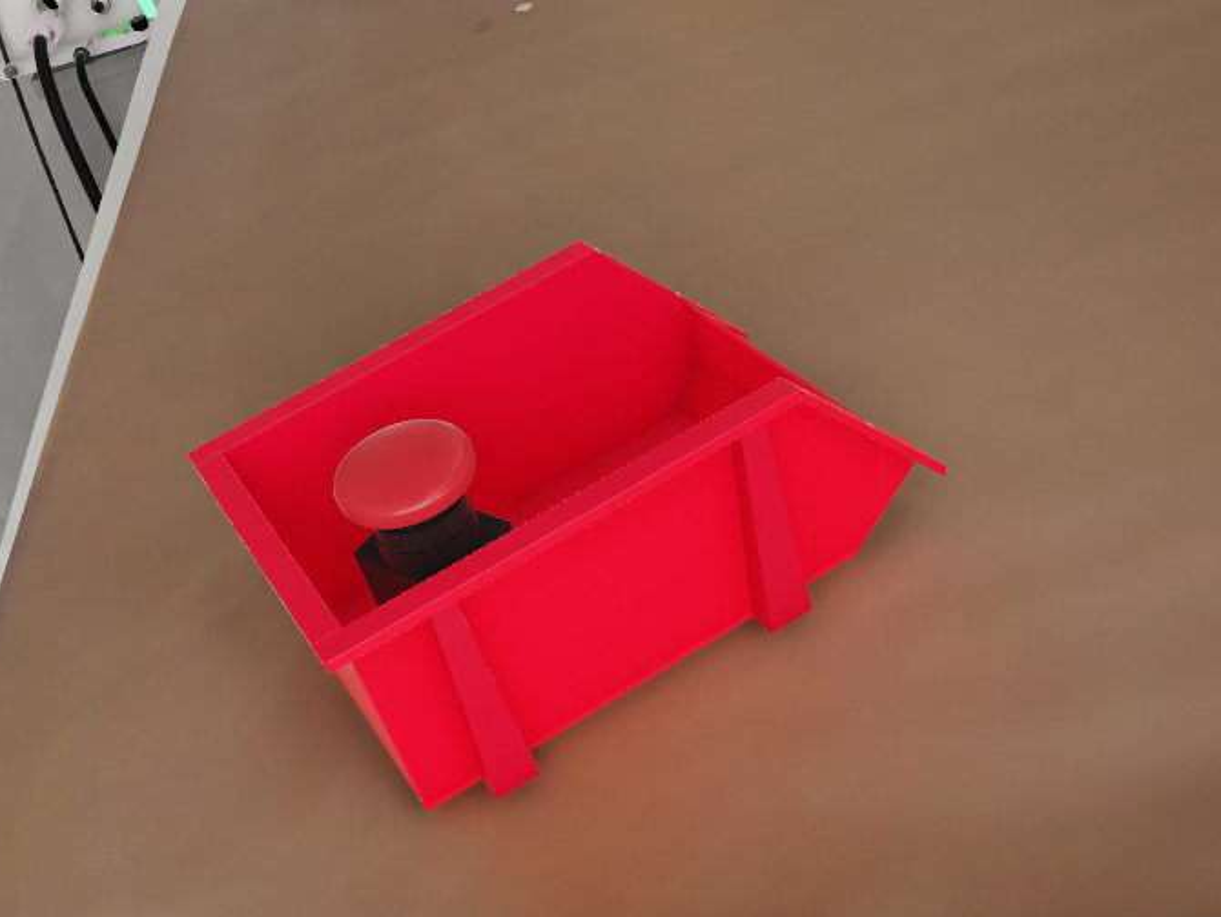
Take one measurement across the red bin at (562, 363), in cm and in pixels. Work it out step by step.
Real span ≈ 12.5 cm
Edges: (469, 300), (685, 658)
Span in pixels = √((685 − 469)² + (658 − 300)²) = 418 px
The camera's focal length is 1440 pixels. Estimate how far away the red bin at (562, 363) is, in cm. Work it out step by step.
Depth = focal length × real span ÷ span in pixels = 1440 × 12.5 ÷ 418 = 43.1 cm
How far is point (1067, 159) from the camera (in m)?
0.529
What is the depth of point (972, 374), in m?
0.460
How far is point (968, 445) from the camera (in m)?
0.438
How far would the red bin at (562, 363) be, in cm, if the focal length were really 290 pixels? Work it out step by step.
Depth = focal length × real span ÷ span in pixels = 290 × 12.5 ÷ 418 = 8.7 cm
